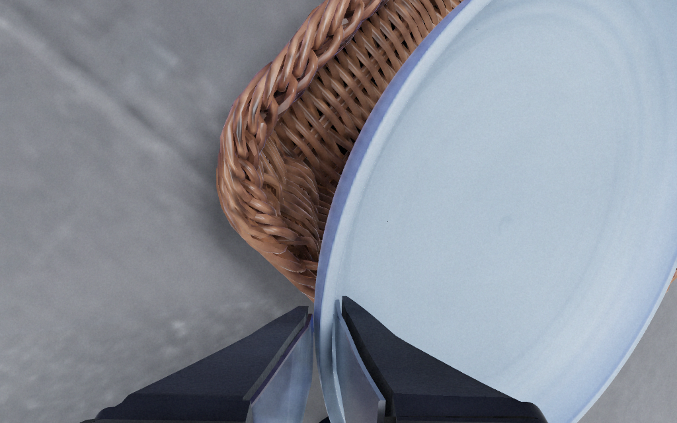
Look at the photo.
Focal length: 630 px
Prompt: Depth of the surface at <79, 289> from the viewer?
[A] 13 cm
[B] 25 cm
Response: B

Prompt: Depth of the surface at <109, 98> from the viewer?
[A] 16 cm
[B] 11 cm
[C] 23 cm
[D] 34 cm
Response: C

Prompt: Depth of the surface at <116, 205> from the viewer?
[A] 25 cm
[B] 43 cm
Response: A

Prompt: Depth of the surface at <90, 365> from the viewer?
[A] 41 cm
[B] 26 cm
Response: B

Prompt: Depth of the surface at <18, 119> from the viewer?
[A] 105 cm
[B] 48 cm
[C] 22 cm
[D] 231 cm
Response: C

